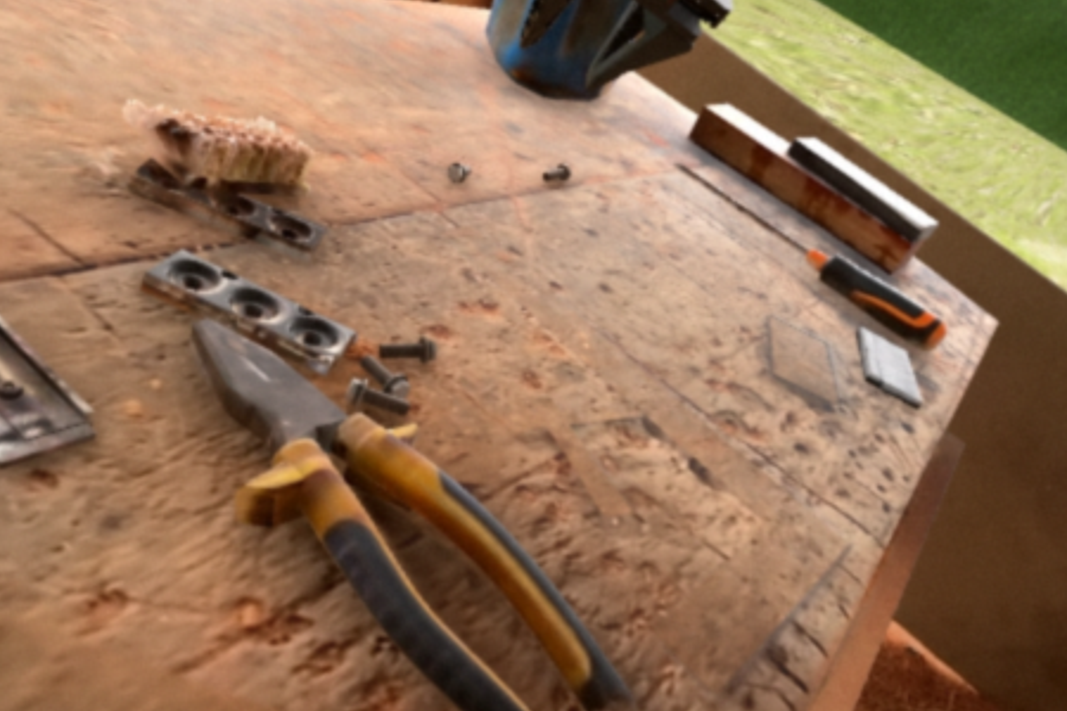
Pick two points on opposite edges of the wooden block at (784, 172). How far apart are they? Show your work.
Real span ≈ 27.0 cm
Edges: (699, 115), (911, 258)
Apparent span = sqrt((911 - 699)^2 + (258 - 115)^2) = 256 px
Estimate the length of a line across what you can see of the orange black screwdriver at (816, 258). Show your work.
Real span ≈ 29.2 cm
Edges: (673, 163), (941, 341)
Apparent span = sqrt((941 - 673)^2 + (341 - 163)^2) = 322 px
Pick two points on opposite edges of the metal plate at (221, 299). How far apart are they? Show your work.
Real span ≈ 8.6 cm
Edges: (154, 266), (343, 354)
Apparent span = sqrt((343 - 154)^2 + (354 - 266)^2) = 208 px
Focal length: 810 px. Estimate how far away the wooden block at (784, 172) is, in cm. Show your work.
Depth = focal length * real span / apparent span = 810 * 27.0 / 256 = 85.4 cm
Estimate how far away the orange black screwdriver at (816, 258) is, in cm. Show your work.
Depth = focal length * real span / apparent span = 810 * 29.2 / 322 = 73.5 cm
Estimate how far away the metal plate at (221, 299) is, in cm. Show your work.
Depth = focal length * real span / apparent span = 810 * 8.6 / 208 = 33.5 cm
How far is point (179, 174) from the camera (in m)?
0.395
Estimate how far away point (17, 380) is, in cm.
27.9
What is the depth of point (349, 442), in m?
0.299
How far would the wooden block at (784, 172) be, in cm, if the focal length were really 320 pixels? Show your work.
Depth = focal length * real span / apparent span = 320 * 27.0 / 256 = 33.8 cm
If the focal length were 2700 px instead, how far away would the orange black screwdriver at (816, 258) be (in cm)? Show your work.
Depth = focal length * real span / apparent span = 2700 * 29.2 / 322 = 244.8 cm
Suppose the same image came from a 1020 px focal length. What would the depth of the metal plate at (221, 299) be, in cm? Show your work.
Depth = focal length * real span / apparent span = 1020 * 8.6 / 208 = 42.2 cm
